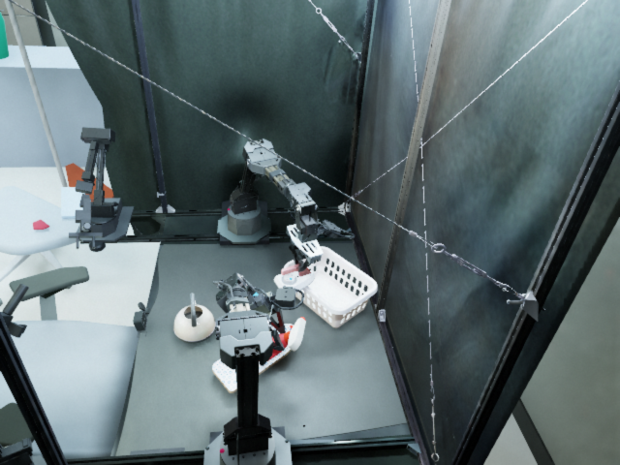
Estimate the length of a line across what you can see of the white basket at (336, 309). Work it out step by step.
Physical span ≈ 20.0 cm
Edges: (317, 313), (351, 264)
Apparent span = sqrt((351 - 317)^2 + (313 - 264)^2) = 60 px
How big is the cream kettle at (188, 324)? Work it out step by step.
Physical span ≈ 12.0 cm
Edges: (176, 336), (207, 308)
Apparent span = sqrt((207 - 176)^2 + (336 - 308)^2) = 42 px
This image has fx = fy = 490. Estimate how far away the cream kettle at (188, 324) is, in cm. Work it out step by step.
Depth = focal length * physical span / apparent span = 490 * 12.0 / 42 = 140.0 cm
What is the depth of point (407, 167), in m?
1.240
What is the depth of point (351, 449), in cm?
121.2
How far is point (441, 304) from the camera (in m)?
1.108
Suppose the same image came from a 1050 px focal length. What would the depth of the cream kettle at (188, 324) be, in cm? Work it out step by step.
Depth = focal length * physical span / apparent span = 1050 * 12.0 / 42 = 300.0 cm
